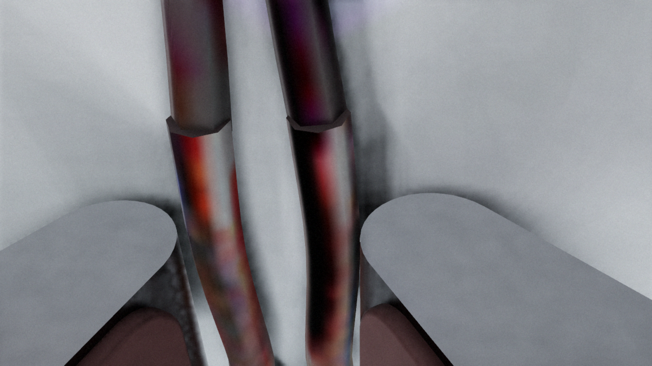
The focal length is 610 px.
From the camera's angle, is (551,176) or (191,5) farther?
(551,176)

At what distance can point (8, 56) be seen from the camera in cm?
8.3

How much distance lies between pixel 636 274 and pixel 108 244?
9.0 cm

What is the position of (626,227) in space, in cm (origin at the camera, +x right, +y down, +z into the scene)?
(5.1, 0.8, 10.3)

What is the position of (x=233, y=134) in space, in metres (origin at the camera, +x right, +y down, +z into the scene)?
(-0.014, -0.007, 0.091)

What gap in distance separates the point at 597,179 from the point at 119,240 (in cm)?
7.3

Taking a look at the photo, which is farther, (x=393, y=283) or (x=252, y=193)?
(x=252, y=193)

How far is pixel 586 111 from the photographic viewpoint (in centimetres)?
8.9

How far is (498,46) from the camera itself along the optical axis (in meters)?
0.083

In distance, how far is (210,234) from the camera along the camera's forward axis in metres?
0.086

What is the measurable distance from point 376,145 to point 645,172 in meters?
0.043

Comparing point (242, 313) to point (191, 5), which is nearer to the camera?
point (191, 5)

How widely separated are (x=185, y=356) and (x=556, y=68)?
0.066m

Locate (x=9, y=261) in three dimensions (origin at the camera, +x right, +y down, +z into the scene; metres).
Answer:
(-0.043, 0.011, 0.082)

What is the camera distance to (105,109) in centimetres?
8.8

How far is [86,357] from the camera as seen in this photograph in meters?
0.071

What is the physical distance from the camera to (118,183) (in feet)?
0.314

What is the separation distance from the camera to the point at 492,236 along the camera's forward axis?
83mm

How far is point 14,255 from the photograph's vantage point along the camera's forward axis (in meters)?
0.083

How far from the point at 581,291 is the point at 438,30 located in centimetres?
3.8

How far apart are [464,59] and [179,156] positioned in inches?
1.60
